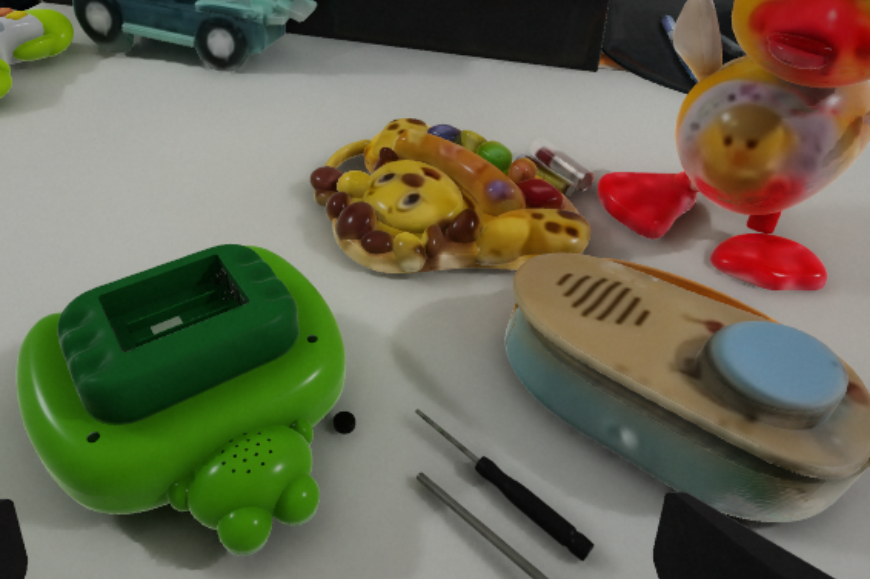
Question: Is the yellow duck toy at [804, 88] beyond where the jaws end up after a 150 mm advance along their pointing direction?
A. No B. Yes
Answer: B.

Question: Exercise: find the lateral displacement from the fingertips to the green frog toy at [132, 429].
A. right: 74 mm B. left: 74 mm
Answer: B.

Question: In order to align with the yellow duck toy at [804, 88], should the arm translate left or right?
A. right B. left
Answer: A.

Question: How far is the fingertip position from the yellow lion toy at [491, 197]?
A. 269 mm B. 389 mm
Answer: A.

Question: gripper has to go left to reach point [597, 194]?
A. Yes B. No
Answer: B.

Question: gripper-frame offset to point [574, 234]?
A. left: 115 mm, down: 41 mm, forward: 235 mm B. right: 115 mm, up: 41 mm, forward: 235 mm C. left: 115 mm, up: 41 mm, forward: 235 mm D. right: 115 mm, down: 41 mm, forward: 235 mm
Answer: D.

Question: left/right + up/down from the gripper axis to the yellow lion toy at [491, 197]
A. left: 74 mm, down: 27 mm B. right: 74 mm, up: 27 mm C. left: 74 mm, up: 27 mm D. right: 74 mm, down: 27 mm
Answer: D.

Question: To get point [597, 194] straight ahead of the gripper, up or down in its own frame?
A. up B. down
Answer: B.

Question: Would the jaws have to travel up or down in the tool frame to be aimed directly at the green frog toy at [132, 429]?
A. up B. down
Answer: B.

